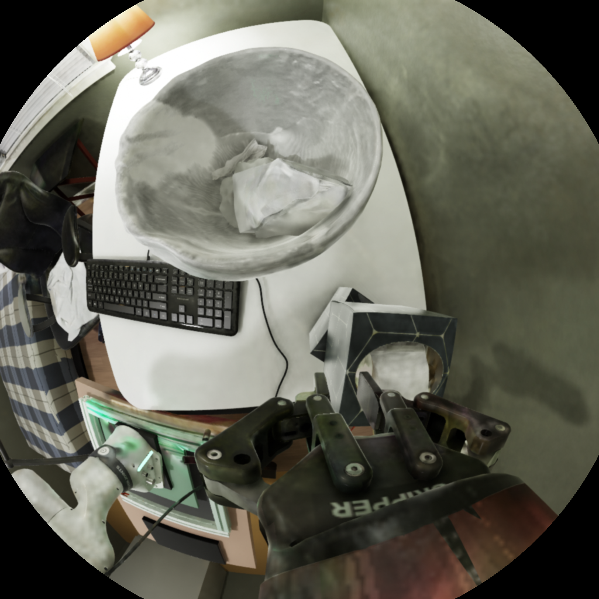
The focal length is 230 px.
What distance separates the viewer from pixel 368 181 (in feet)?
0.550

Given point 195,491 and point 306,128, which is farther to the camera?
point 195,491

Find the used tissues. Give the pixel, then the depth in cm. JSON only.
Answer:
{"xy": [250, 209], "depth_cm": 23.4}

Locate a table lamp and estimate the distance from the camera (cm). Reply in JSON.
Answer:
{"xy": [152, 80], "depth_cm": 40.3}

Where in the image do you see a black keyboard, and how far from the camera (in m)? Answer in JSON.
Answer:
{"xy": [162, 290], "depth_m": 0.428}

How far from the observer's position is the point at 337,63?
0.409m

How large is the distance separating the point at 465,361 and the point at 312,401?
41.8 cm

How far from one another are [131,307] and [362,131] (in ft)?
1.790

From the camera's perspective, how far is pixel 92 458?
0.277 meters

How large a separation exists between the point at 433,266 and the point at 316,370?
13.16 inches

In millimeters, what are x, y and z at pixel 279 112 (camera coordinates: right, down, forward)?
(-29, -276, 265)

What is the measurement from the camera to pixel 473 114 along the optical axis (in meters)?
0.187

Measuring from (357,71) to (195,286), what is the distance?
0.741m

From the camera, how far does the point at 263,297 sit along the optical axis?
0.449 m

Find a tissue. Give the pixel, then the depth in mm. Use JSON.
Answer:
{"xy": [230, 164], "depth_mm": 301}

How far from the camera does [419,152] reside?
0.363 m

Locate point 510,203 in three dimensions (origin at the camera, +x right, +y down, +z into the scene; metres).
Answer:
(0.274, -0.125, 0.194)

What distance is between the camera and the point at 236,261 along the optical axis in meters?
0.169

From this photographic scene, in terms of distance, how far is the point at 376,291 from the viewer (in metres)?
0.446

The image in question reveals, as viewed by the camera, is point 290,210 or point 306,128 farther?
point 306,128

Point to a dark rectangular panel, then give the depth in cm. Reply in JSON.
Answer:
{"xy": [205, 544], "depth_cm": 47.8}

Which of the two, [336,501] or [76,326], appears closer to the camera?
[336,501]
